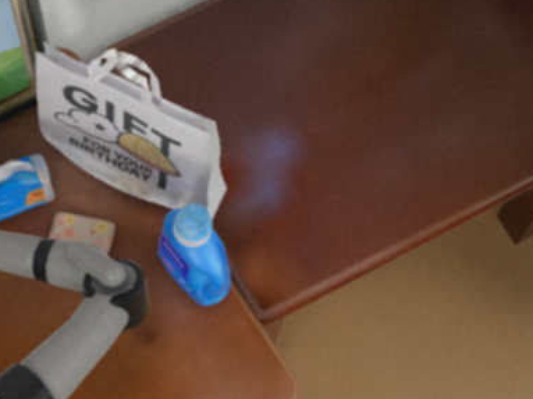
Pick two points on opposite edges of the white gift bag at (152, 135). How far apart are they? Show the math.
Actual span ≈ 35.0 cm
Edges: (36, 77), (219, 169)
Apparent span = √((219 - 36)² + (169 - 77)²) = 205 px
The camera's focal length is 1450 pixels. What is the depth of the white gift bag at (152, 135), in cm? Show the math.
Depth = focal length · actual span / apparent span = 1450 · 35.0 / 205 = 247.6 cm
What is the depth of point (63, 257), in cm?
206.2
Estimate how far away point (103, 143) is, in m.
2.471
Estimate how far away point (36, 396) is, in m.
1.904
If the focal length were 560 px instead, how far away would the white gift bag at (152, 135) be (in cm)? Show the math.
Depth = focal length · actual span / apparent span = 560 · 35.0 / 205 = 95.6 cm
